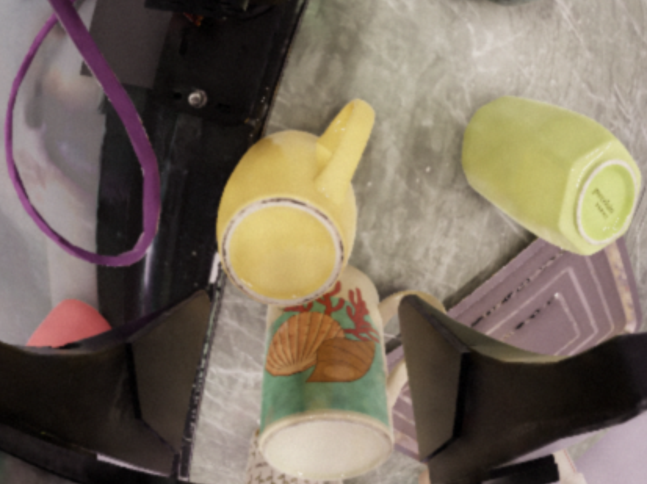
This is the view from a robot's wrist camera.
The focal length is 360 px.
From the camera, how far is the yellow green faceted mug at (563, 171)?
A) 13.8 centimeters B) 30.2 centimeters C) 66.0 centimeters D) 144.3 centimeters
A
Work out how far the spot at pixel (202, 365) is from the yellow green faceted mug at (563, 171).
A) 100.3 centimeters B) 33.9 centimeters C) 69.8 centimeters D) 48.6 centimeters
B
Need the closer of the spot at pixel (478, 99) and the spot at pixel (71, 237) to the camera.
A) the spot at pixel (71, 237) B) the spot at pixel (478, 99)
B
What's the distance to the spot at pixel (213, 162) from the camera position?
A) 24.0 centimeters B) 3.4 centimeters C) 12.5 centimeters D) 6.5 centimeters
A
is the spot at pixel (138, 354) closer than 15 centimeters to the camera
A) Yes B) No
A
